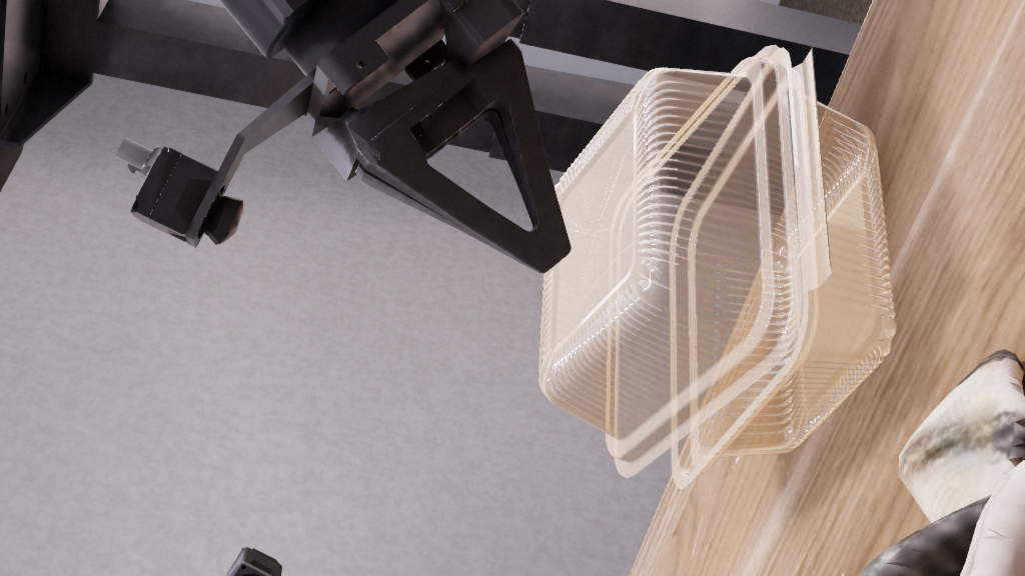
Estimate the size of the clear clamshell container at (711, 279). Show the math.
Actual size ≈ 13.8 cm
Edges: (686, 69), (729, 456)
Apparent size = sqrt((729 - 686)^2 + (456 - 69)^2) = 389 px
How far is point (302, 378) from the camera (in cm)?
213.8
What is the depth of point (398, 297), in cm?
237.9
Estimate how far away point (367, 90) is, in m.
0.522
